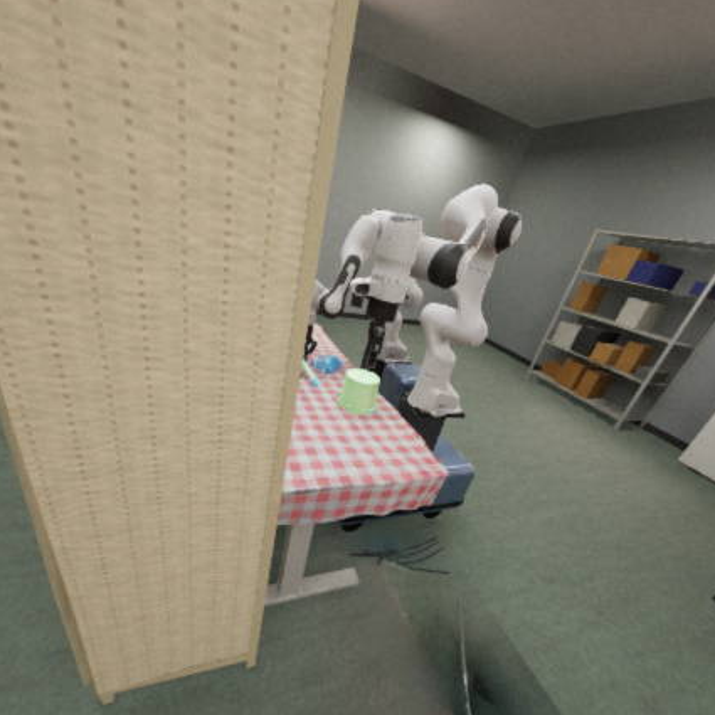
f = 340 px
Q1. From this vantage point, how far off is the surface at column 88, row 157?
A1. 43.1 cm.

Q2. From this vantage point, how far off is the green bucket at pixel column 352, row 396?
A2. 118.6 cm.

Q3. From this vantage point, how far off is the folding screen at pixel column 174, row 39?
A3. 42.8 cm.

Q4. From this vantage point, how far off is the surface at column 51, row 360?
A4. 48.5 cm.

Q5. From this vantage point, how far off is the surface at column 111, row 335?
A5. 50.5 cm.

Q6. From this vantage point, how far off is the surface at column 229, row 603?
A6. 84.0 cm.

Q7. Need to know if the surface at column 147, row 360 is further from the camera than the surface at column 101, row 12. True or false?
A7. True.

